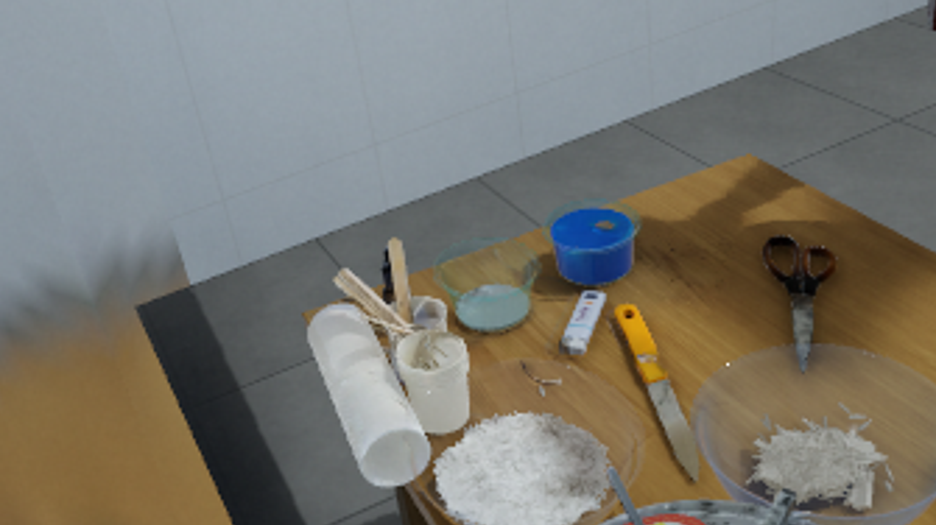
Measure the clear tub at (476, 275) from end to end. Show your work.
Real size ≈ 9.9 cm
Edges: (435, 284), (533, 284)
Size in pixels = 533 - 435 = 98 px
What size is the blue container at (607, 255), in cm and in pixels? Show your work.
Real size ≈ 8.8 cm
Edges: (547, 241), (634, 241)
Size in pixels = 634 - 547 = 87 px
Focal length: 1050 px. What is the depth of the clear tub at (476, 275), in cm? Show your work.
Depth = focal length · real size / size in pixels = 1050 · 9.9 / 98 = 106.1 cm
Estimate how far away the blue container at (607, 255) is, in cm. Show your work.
Depth = focal length · real size / size in pixels = 1050 · 8.8 / 87 = 106.2 cm
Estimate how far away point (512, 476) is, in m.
0.86
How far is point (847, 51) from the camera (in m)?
2.55
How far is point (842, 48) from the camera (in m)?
2.56
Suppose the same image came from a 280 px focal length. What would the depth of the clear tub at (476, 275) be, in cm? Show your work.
Depth = focal length · real size / size in pixels = 280 · 9.9 / 98 = 28.3 cm
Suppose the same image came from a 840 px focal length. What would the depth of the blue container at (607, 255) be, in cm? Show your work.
Depth = focal length · real size / size in pixels = 840 · 8.8 / 87 = 85.0 cm
